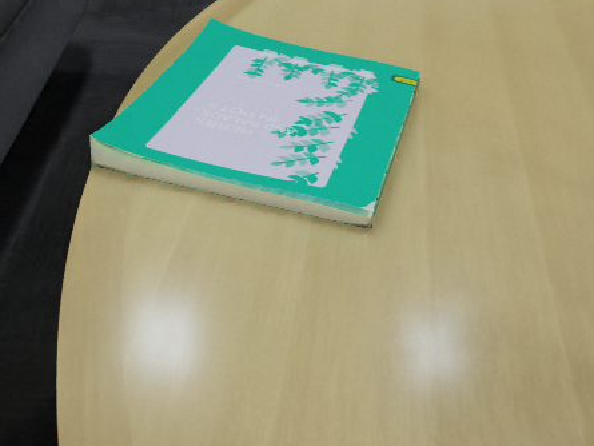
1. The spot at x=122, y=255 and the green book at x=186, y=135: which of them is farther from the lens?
The green book at x=186, y=135.
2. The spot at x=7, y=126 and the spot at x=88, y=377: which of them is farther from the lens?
The spot at x=7, y=126.
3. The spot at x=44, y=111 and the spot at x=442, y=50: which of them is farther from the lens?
The spot at x=44, y=111.
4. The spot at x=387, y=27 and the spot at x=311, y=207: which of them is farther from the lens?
The spot at x=387, y=27.
